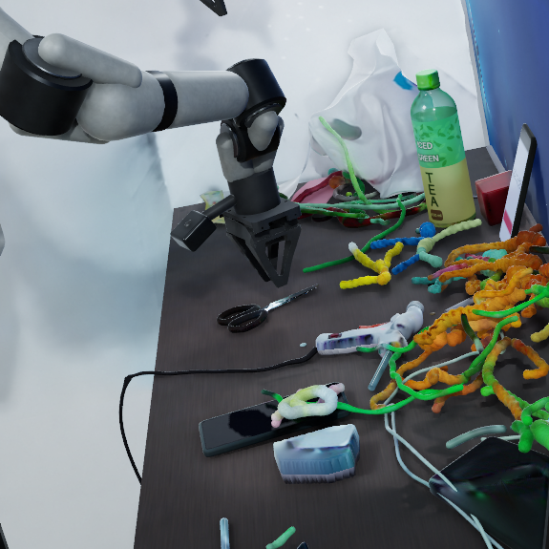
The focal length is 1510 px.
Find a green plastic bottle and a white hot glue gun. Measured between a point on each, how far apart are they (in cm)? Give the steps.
Green plastic bottle: pixel (435, 123), depth ≈ 196.2 cm
White hot glue gun: pixel (374, 336), depth ≈ 169.7 cm
Offset across the image ≈ 27.8 cm
Depth offset = 196.2 - 169.7 = 26.5 cm
Distance = sqrt(offset across the image^2 + depth offset^2) = sqrt(27.8^2 + 26.5^2) = 38.4 cm
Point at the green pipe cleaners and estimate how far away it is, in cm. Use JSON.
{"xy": [424, 395], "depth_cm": 152.0}
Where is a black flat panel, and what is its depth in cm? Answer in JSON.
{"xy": [502, 473], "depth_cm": 138.1}
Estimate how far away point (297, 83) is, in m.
2.268
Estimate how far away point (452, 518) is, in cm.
135.5
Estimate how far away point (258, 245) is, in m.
1.777
